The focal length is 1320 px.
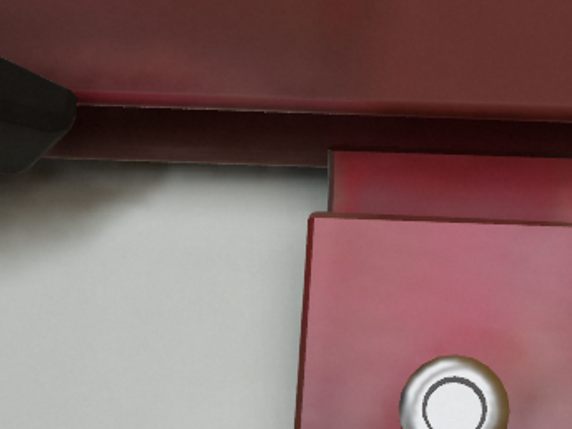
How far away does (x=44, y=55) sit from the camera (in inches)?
4.64

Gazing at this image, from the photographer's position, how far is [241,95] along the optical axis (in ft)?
0.376

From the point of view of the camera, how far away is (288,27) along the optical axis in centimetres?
11.6

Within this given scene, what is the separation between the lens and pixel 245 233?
0.427ft

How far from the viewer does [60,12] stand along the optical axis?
0.391ft

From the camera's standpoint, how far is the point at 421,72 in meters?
0.114

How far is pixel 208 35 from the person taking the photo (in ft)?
0.384
